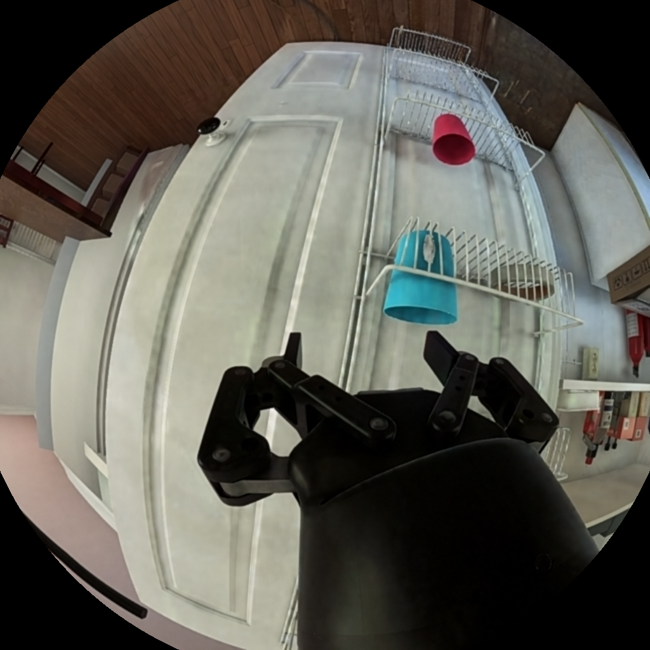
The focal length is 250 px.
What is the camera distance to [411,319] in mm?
270

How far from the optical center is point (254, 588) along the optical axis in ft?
0.794

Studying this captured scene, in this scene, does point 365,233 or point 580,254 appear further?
point 580,254

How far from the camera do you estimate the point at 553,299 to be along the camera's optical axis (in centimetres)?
34.6

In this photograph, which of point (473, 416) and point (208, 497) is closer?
point (473, 416)

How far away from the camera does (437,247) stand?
0.209 meters

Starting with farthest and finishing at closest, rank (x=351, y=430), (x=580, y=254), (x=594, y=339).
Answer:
(x=580, y=254) > (x=594, y=339) > (x=351, y=430)

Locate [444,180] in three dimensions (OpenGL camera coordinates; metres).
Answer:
(0.215, 0.261, -0.354)

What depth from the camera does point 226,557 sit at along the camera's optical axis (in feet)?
0.851

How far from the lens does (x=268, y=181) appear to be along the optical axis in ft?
1.196

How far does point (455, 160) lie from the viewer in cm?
33.0

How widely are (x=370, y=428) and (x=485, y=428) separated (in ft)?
0.153

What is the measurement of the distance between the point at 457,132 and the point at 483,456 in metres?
0.438

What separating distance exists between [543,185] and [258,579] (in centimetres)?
158.5

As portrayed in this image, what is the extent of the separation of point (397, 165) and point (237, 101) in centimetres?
47.2

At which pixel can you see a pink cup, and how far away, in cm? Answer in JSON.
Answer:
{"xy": [452, 147], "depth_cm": 33.2}

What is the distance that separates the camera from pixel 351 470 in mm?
63

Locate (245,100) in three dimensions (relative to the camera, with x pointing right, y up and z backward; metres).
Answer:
(-0.206, 0.581, -0.423)
